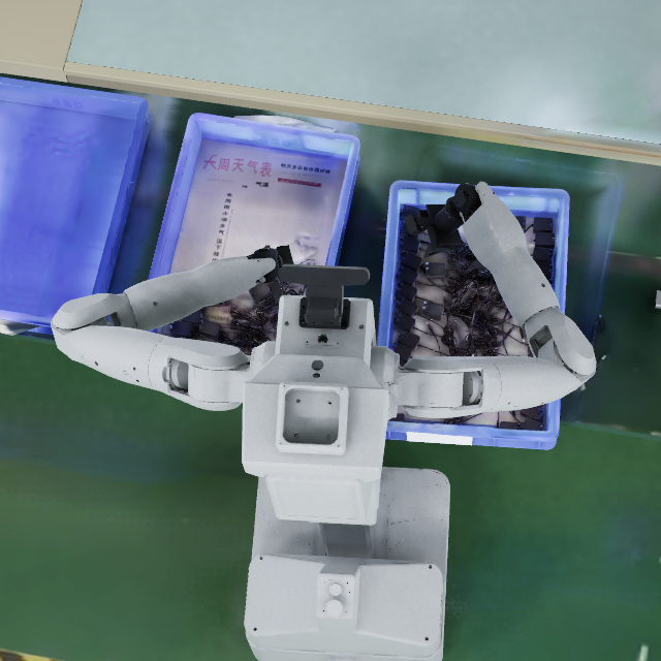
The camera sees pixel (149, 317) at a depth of 3.99 m.
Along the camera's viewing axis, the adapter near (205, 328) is 4.40 m out.
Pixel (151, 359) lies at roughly 3.76 m from the camera.
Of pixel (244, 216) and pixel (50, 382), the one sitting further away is pixel (50, 382).
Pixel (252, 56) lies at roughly 4.10 m from the camera.
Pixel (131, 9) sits 4.17 m from the camera.
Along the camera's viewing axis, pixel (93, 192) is 4.58 m out.
